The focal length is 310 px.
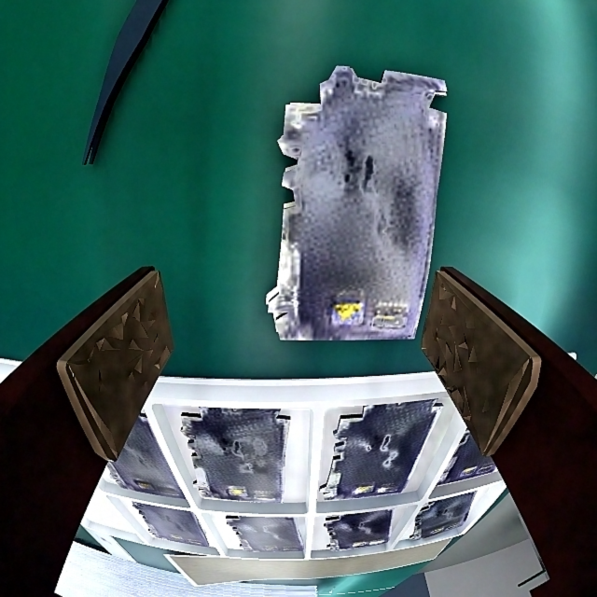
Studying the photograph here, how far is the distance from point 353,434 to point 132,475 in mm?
144

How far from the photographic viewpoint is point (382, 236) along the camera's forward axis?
0.098 metres

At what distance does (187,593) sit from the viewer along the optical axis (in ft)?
0.851

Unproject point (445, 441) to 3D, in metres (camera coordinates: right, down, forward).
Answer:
(0.083, 0.081, 0.149)

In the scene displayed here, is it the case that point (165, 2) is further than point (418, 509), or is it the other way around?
point (418, 509)

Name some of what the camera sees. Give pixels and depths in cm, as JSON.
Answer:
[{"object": "black tweezers", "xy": [143, 28], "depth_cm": 6.6}]

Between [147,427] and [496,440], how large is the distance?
0.153m

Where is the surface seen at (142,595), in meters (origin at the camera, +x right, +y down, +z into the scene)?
(-0.209, 0.398, 0.237)

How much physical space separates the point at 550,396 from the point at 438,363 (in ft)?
0.114

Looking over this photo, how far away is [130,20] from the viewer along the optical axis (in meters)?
0.063

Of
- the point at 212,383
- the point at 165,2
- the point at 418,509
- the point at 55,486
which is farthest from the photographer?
the point at 418,509

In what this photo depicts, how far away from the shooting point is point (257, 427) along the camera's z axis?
136mm

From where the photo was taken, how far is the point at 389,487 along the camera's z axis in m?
0.165

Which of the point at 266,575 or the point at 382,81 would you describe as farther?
the point at 266,575

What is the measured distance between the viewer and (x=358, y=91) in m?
0.079

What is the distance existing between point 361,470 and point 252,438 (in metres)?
0.067

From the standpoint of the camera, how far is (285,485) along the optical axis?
0.539 feet

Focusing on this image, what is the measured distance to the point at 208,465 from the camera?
0.150 meters
